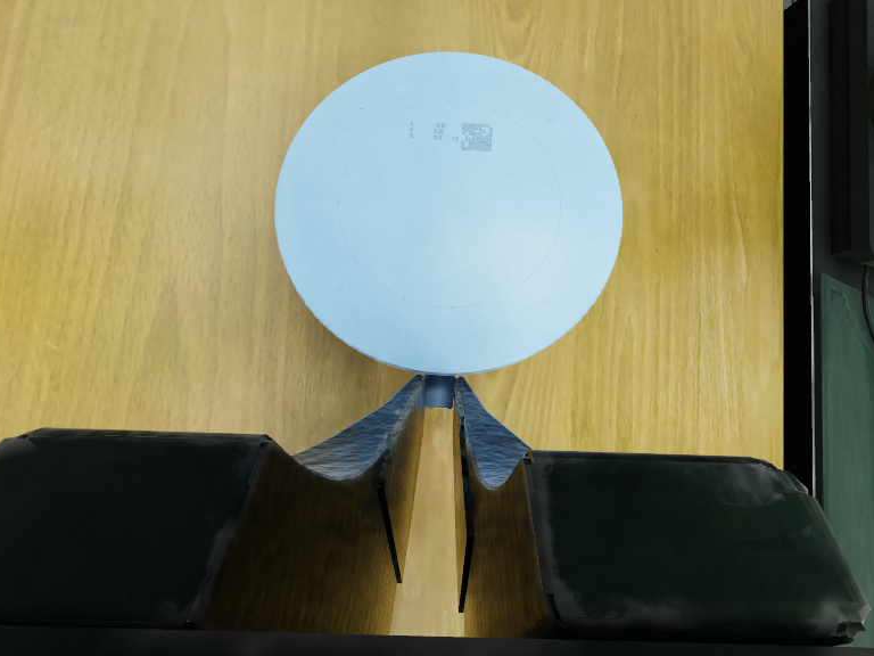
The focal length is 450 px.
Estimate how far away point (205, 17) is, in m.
0.19
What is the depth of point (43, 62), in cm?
16.8
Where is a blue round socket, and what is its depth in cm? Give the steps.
Pixel: (409, 212)
Edges: (329, 94), (567, 332)
Size in the image = √((567 - 329)² + (332 - 94)²) = 337 px
Physical size ≈ 10.4 cm
Distance from the camera = focal length · physical size / size in the image = 450 · 10.4 / 337 = 13.9 cm
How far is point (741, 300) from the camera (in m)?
0.26
